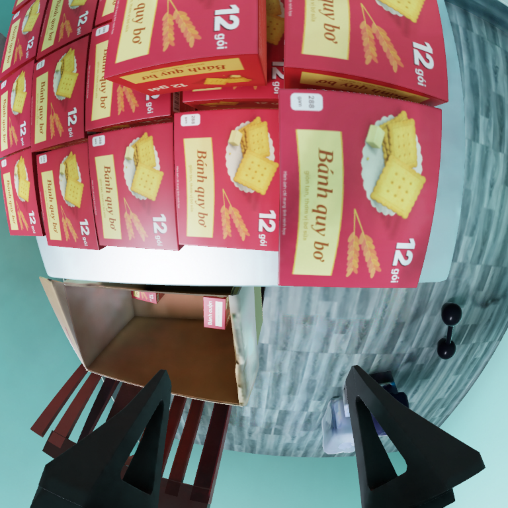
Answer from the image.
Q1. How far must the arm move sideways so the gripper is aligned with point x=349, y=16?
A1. Right by 4.6 cm.

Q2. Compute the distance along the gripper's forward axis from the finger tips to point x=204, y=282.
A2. 23.1 cm.

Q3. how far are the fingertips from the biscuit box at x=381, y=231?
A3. 10.1 cm.

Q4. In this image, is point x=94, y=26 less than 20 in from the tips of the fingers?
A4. Yep.

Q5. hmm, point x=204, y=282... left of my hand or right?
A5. Left.

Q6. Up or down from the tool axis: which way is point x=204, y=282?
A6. Down.

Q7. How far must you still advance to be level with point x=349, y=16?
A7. 5.8 cm.

